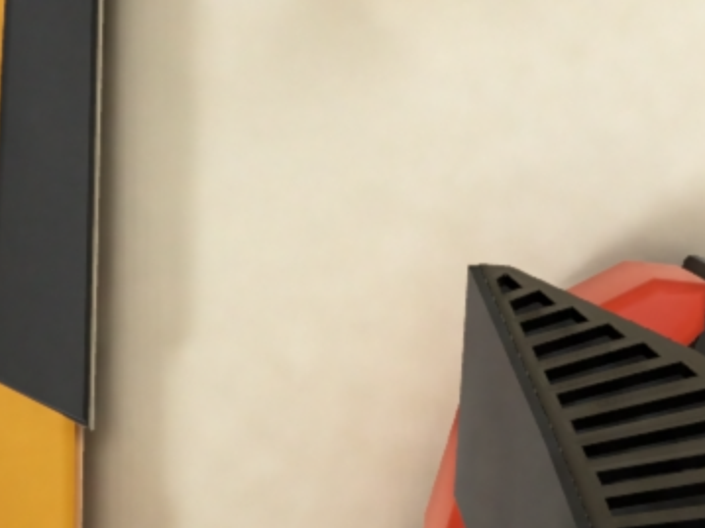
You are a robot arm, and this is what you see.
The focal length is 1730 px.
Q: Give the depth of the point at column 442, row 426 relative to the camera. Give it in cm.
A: 23.5 centimeters
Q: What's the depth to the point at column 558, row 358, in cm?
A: 16.0 centimeters
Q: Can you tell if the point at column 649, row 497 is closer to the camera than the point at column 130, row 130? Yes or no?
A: yes
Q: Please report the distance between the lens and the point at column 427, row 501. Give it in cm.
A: 23.4 centimeters
